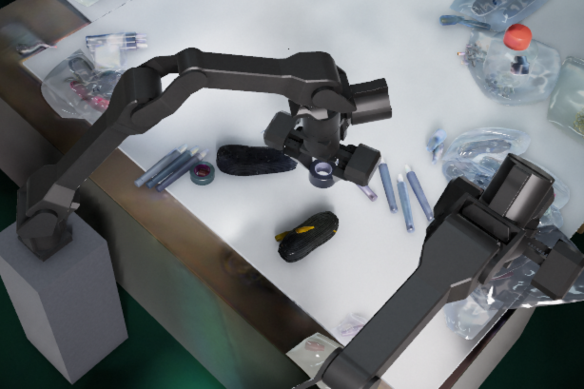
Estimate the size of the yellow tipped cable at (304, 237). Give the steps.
True span ≈ 11.7 cm
Edge pixels: (278, 252), (338, 220)
Span in the image = √((338 - 278)² + (252 - 220)²) = 68 px
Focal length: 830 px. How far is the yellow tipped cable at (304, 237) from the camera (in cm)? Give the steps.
Distance from the camera = focal length × true span / span in the image = 830 × 11.7 / 68 = 142.8 cm
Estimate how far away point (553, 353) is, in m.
1.666
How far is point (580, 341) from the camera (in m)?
1.684
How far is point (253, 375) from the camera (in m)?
1.431
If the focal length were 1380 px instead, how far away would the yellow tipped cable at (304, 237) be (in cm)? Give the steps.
Distance from the camera = focal length × true span / span in the image = 1380 × 11.7 / 68 = 237.4 cm
